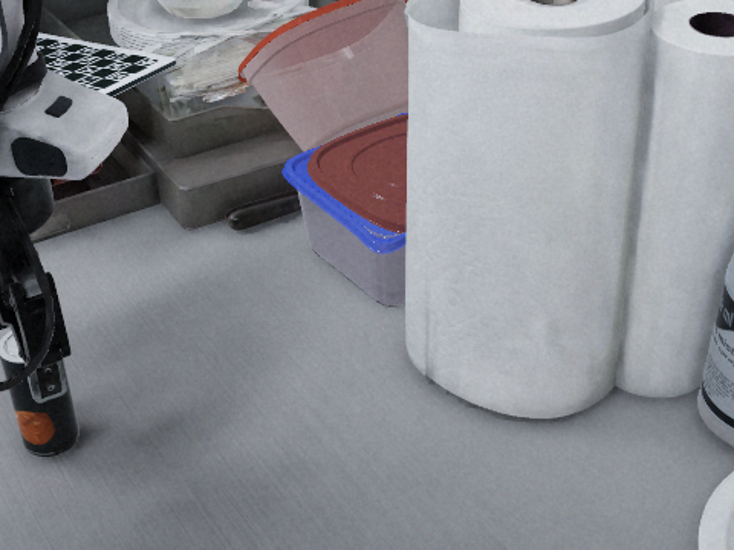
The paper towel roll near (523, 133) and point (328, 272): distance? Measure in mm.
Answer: 318
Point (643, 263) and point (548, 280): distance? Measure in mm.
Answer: 79
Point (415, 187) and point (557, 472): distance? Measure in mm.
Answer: 222
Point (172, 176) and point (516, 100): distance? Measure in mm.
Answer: 431
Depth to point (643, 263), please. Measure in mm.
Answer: 775
